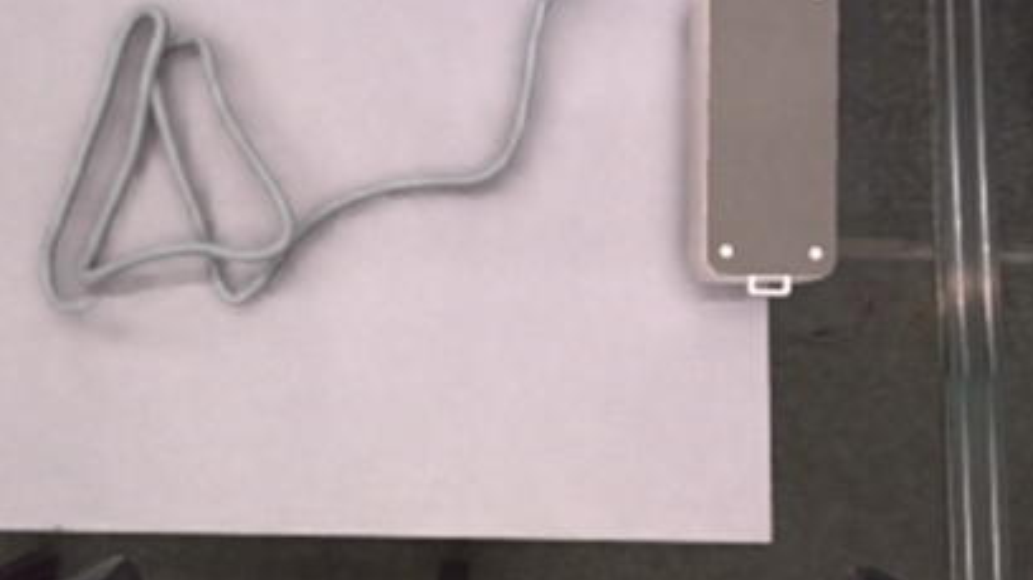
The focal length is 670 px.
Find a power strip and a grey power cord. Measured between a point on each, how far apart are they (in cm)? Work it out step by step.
Power strip: at (778, 236), depth ≈ 35.6 cm
Grey power cord: at (82, 155), depth ≈ 36.9 cm
Gap in the image plane ≈ 37.8 cm
Depth gap = 36.9 − 35.6 = 1.3 cm
Distance = √(gap in the image plane² + depth gap²) = √(37.8² + 1.3²) = 37.8 cm
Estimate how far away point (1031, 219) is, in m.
1.025
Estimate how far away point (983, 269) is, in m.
1.003
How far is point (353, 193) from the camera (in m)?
0.379
